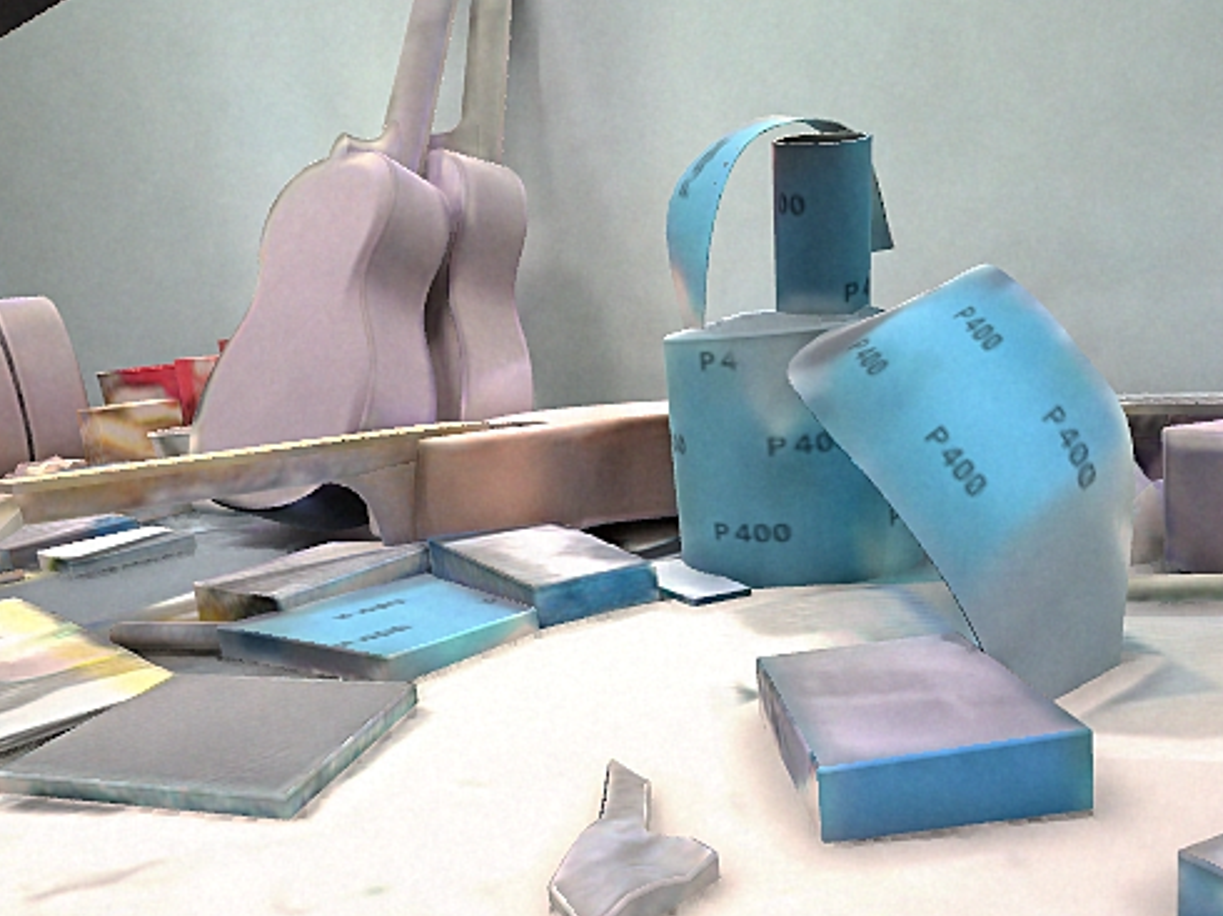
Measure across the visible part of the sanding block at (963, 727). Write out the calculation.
Real span ≈ 8.8 cm
Edges: (778, 751), (1072, 714)
Apparent span = √((1072 - 778)² + (751 - 714)²) = 296 px
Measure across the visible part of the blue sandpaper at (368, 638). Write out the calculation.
Real span ≈ 11.7 cm
Edges: (269, 663), (516, 602)
Apparent span = √((516 - 269)² + (663 - 602)²) = 254 px
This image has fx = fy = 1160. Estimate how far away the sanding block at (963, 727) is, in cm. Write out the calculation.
Depth = focal length · real span / apparent span = 1160 · 8.8 / 296 = 34.5 cm
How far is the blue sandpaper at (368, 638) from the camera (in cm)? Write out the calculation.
Depth = focal length · real span / apparent span = 1160 · 11.7 / 254 = 53.4 cm
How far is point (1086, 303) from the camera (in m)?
0.71
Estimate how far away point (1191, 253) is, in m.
0.67
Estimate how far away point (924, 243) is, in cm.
77.3
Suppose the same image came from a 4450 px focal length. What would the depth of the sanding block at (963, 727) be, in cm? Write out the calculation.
Depth = focal length · real span / apparent span = 4450 · 8.8 / 296 = 132.3 cm
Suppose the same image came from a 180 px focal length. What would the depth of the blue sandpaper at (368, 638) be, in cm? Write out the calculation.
Depth = focal length · real span / apparent span = 180 · 11.7 / 254 = 8.3 cm
